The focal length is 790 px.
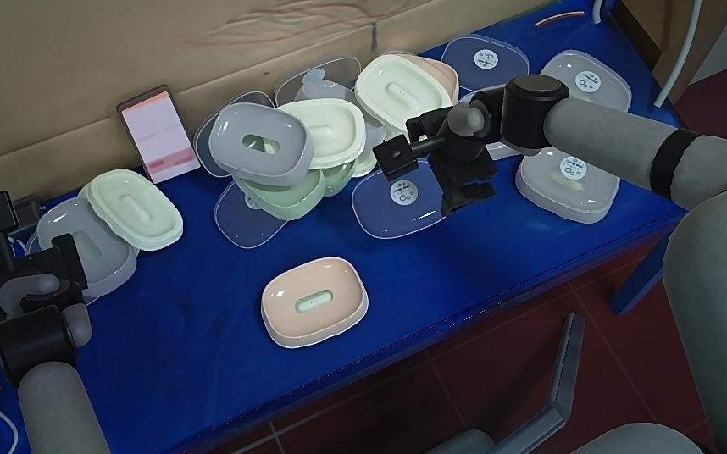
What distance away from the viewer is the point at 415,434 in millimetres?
1550

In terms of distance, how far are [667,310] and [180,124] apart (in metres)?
1.108

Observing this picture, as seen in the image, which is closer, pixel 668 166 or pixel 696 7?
pixel 668 166

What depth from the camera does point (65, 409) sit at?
2.217 ft

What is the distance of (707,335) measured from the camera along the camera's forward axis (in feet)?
1.207

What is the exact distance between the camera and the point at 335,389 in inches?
41.06

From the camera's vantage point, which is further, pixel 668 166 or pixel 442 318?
pixel 442 318

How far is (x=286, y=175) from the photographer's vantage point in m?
1.013

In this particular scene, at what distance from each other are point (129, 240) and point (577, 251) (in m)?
0.602

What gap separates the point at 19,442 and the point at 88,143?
1.274ft

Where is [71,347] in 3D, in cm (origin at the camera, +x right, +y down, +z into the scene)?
(-26.6, 11.0, 72.0)

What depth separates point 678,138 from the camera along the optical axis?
26.92 inches

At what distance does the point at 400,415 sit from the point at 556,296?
0.414m

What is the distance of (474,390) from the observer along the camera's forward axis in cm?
158.5

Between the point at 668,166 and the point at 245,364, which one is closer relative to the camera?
the point at 668,166

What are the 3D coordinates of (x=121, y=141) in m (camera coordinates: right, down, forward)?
(-0.330, -0.116, 1.073)

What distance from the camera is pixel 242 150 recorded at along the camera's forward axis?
104.5 centimetres
